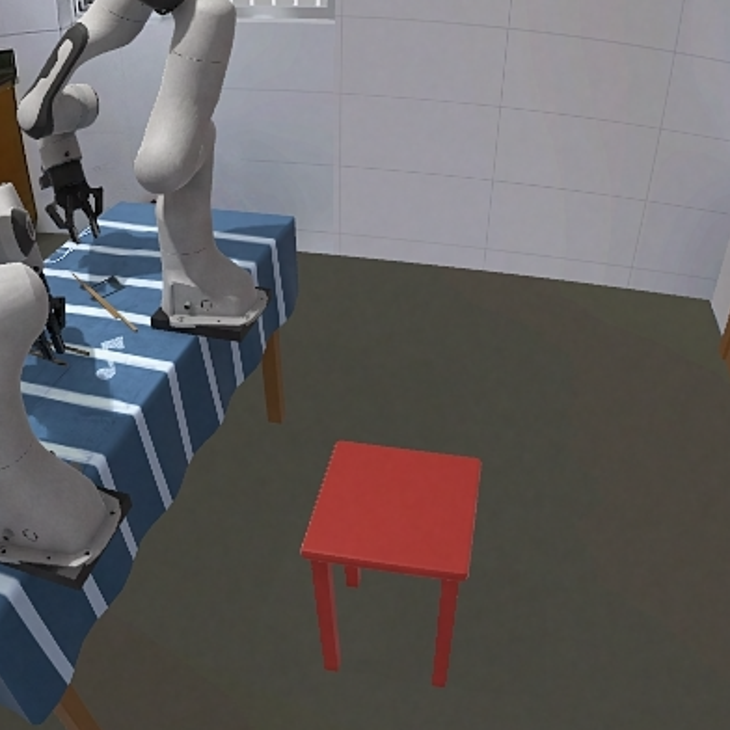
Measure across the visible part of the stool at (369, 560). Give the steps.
True size ≈ 29.6 cm
Edges: (302, 552), (469, 574)
Size in the image = √((469 - 302)² + (574 - 552)²) = 168 px
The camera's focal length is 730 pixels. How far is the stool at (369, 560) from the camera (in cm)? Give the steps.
Depth = focal length · true size / size in the image = 730 · 29.6 / 168 = 128.6 cm
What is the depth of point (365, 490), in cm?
136.9
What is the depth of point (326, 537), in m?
1.270
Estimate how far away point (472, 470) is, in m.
1.435
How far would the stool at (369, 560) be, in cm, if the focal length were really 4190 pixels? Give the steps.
Depth = focal length · true size / size in the image = 4190 · 29.6 / 168 = 738.2 cm
